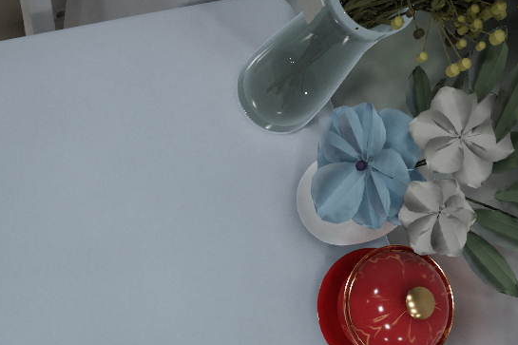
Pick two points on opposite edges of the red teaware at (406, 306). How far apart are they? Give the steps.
Actual span ≈ 9.3 cm
Endpoints: (347, 306), (448, 306)
Span in pixels = 448 − 347 = 101 px
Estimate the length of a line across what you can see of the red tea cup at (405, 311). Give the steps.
Actual span ≈ 10.9 cm
Endpoints: (352, 268), (444, 342)
Span in pixels = √((444 − 352)² + (342 − 268)²) = 118 px
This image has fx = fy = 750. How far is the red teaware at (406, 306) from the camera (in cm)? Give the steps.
Depth = focal length × actual span ÷ span in pixels = 750 × 9.3 ÷ 101 = 69.1 cm
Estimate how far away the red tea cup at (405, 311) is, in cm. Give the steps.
Depth = focal length × actual span ÷ span in pixels = 750 × 10.9 ÷ 118 = 69.3 cm
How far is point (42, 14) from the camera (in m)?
0.761
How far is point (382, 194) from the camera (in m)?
0.541
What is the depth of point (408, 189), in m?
0.499
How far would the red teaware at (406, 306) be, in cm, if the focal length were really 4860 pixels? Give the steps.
Depth = focal length × actual span ÷ span in pixels = 4860 × 9.3 ÷ 101 = 447.5 cm
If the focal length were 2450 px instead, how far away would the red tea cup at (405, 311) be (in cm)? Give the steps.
Depth = focal length × actual span ÷ span in pixels = 2450 × 10.9 ÷ 118 = 226.3 cm
